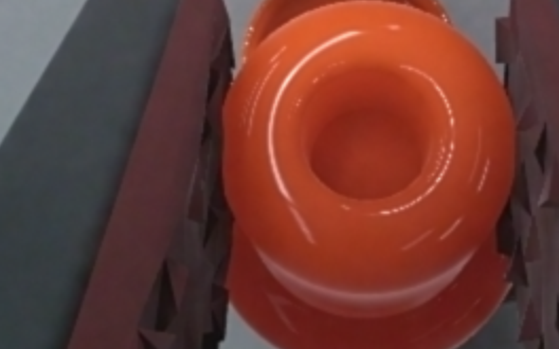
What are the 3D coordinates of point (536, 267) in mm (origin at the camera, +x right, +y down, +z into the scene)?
(14, 5, 60)

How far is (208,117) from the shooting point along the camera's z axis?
0.199 feet

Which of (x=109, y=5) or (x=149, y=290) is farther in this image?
(x=109, y=5)

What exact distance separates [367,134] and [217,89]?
0.015 metres

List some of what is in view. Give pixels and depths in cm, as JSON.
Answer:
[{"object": "orange stepped cylinder", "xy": [329, 278], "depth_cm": 6.5}]

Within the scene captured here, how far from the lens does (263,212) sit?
2.54 inches

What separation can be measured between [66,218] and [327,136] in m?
0.030

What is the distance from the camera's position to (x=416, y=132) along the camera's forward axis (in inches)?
2.84

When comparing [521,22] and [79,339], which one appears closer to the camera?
[79,339]

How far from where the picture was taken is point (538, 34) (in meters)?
0.061

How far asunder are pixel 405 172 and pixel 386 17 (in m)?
0.011

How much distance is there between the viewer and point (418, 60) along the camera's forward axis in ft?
0.213

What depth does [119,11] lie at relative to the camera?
65 millimetres

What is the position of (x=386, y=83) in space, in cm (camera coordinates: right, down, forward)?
(0.6, -0.5, 6.8)

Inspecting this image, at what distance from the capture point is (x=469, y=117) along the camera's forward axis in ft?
0.210

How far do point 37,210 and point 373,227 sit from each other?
0.022 meters

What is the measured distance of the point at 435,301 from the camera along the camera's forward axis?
85mm
